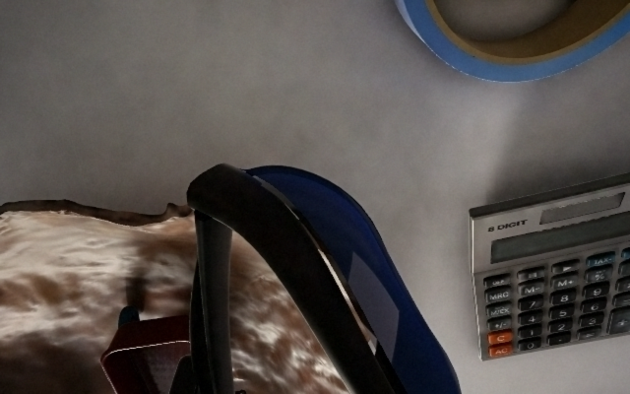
What's the distance between the gripper's fingertips and pixel [377, 70]? Round it.
I estimate 12cm.
Straight-line distance, gripper fingertips to pixel [574, 371]? Round it.
It's 28cm.
Figure out the distance from the fingertips to pixel [34, 295]. Round it.
Close to 16cm.
